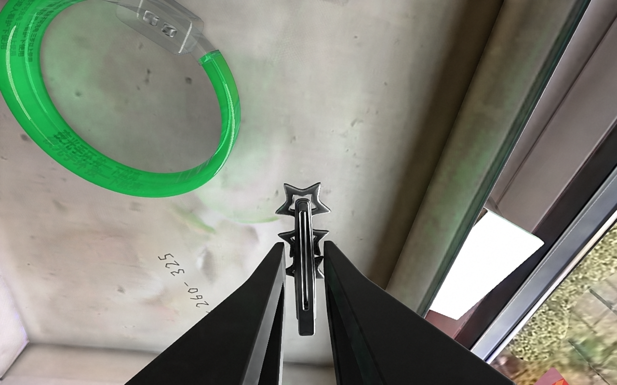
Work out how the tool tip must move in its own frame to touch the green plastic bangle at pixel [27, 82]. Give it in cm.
left: 9.5, then up: 6.0, then forward: 2.4
